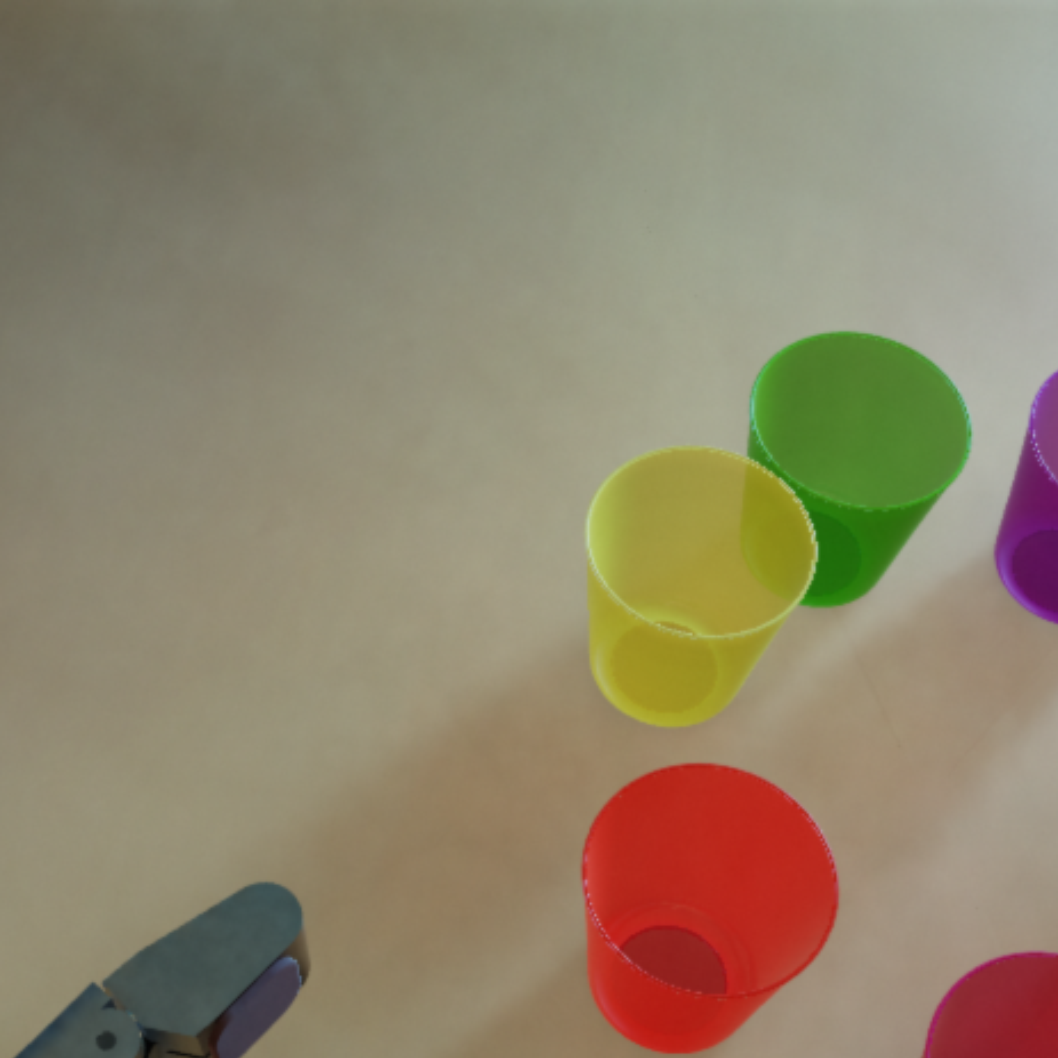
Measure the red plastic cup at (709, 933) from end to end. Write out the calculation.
True span ~ 9.4 cm
Edge pixels: (709, 763), (709, 1048)
Span in pixels = 1048 - 763 = 285 px
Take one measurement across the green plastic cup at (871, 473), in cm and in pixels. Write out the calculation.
True span ~ 8.3 cm
Edge pixels: (824, 333), (898, 552)
Span in pixels = sqrt((898 - 824)**2 + (552 - 333)**2) = 231 px
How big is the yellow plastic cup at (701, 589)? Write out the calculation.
True span ~ 9.8 cm
Edge pixels: (701, 446), (701, 721)
Span in pixels = 721 - 446 = 275 px
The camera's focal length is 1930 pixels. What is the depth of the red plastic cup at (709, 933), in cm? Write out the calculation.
Distance = focal length * true span / span in pixels = 1930 * 9.4 / 285 = 63.7 cm
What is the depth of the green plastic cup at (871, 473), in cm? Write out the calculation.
Distance = focal length * true span / span in pixels = 1930 * 8.3 / 231 = 69.3 cm
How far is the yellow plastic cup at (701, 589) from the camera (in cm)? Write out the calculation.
Distance = focal length * true span / span in pixels = 1930 * 9.8 / 275 = 68.8 cm
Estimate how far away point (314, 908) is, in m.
0.664
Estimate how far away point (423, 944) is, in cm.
66.0
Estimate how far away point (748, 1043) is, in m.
0.650
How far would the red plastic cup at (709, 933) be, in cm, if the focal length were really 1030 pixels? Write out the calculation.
Distance = focal length * true span / span in pixels = 1030 * 9.4 / 285 = 34.0 cm
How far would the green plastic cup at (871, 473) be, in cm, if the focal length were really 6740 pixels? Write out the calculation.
Distance = focal length * true span / span in pixels = 6740 * 8.3 / 231 = 242.2 cm
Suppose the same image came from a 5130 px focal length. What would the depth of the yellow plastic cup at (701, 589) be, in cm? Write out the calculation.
Distance = focal length * true span / span in pixels = 5130 * 9.8 / 275 = 182.8 cm
